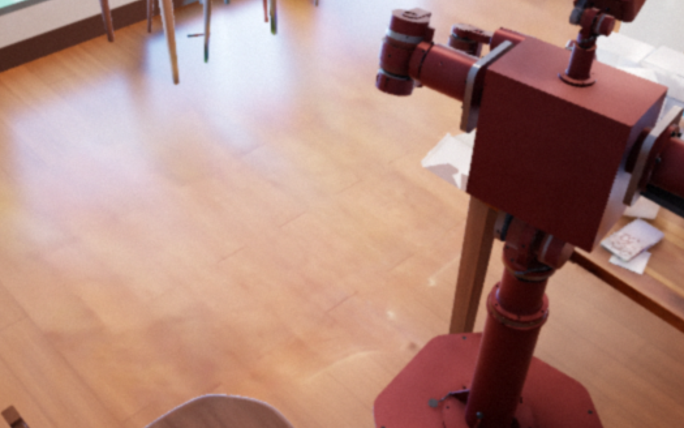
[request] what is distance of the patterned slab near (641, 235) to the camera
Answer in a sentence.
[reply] The depth is 1.96m.
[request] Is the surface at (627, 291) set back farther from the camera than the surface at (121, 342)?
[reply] No.
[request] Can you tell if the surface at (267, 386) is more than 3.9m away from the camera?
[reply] No.
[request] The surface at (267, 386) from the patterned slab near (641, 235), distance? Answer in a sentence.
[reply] The distance is about 1.23m.
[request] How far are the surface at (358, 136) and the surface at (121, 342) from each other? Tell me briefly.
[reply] 1.44m or so.
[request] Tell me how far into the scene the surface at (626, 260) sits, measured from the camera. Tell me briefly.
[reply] Roughly 1.89m.
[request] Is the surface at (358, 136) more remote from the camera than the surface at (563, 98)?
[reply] Yes.
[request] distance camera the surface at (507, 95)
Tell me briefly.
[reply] Depth: 1.47m.
